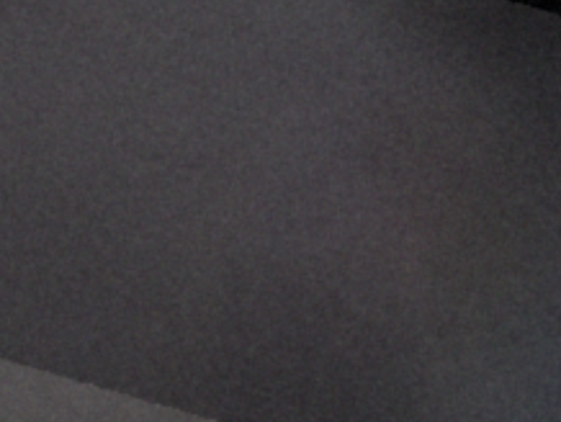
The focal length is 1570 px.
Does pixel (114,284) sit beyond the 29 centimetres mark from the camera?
Nope.
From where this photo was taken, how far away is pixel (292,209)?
21.5 centimetres.
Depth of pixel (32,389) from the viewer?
21.0 centimetres.
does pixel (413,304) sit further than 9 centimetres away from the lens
Yep.
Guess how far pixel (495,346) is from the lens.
21.5 centimetres.
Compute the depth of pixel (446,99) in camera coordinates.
21.7 centimetres.
